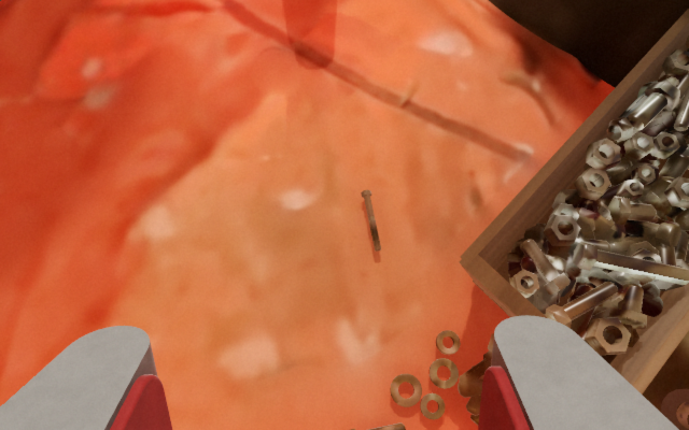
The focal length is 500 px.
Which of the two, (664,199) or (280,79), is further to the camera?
(280,79)

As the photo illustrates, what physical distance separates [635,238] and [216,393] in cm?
18.2

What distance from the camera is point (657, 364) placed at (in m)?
0.17

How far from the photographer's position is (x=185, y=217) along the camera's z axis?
23.2 centimetres

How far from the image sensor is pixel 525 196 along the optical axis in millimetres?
186

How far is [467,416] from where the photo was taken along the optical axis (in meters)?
0.20

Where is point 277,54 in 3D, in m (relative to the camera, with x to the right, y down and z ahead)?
(-0.035, -0.083, 0.260)

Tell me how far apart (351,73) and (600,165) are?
0.12m

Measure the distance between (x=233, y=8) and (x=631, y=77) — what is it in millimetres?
192

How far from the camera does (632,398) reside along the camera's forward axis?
0.10 m

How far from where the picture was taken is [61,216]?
9.09 inches

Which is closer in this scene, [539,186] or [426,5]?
[539,186]

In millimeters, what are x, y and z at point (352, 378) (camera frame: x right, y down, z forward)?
(3, 68, 209)

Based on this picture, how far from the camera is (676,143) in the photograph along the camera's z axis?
0.668ft

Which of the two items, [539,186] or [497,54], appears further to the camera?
[497,54]

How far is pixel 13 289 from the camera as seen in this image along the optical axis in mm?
220

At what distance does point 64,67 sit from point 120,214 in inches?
3.49
